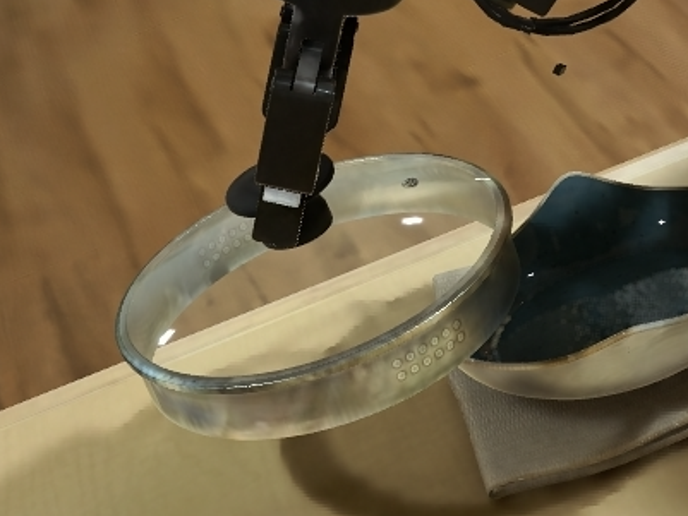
is the bowl at (603, 331) further away than 200 cm from cam
Answer yes or no.
no

Compute the depth of the clear glass lid at (398, 318) in camera coordinates. I need it in centimeters.
around 88.9 cm

In this photo, does the spot at (594, 234) lie less than 40 cm from the point the shot was taken from? Answer yes or no.
no

Camera distance of the spot at (596, 117)? I need it in centimeters.
around 272.2 cm

